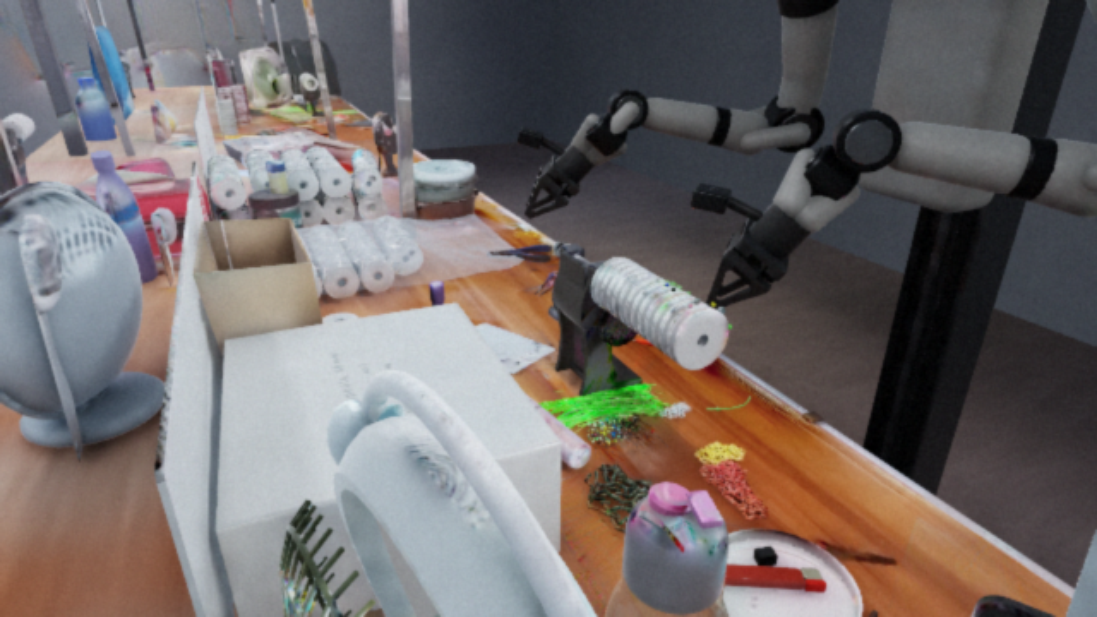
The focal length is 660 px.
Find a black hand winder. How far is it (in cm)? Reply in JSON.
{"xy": [578, 311], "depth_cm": 74.8}
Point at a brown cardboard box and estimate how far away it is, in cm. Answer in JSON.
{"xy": [263, 264], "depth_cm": 85.2}
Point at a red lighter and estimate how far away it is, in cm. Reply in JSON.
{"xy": [789, 575], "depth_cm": 52.1}
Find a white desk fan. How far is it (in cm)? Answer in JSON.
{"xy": [412, 544], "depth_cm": 24.5}
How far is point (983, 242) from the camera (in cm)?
99.4
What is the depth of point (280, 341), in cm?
66.9
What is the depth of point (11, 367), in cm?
60.7
